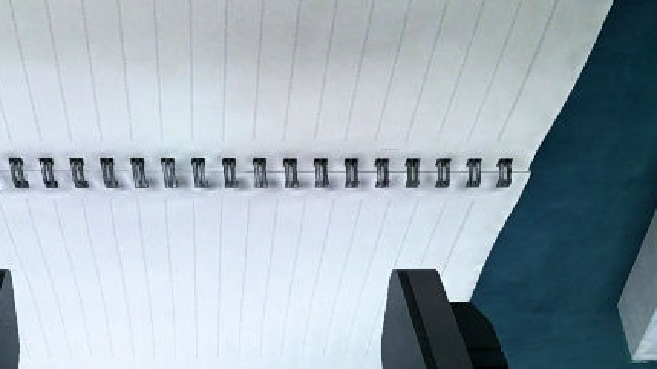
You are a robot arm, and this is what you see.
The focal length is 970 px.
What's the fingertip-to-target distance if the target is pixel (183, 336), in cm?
approx 20.0cm
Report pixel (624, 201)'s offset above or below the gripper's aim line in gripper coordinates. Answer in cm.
It's 5.8cm down in the gripper's frame.
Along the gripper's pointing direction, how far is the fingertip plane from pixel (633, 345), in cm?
About 12.1cm along the axis.
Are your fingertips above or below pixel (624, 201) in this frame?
The fingertips appear below pixel (624, 201) in the frame.
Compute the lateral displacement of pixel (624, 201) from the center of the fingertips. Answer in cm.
It's 12.9cm right.
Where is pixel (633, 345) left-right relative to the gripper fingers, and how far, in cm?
Probably 14.8cm right.
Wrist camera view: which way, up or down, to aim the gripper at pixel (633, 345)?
Down in the wrist-cam view.
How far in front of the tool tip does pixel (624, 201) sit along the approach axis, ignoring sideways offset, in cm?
11.7cm along the approach axis.
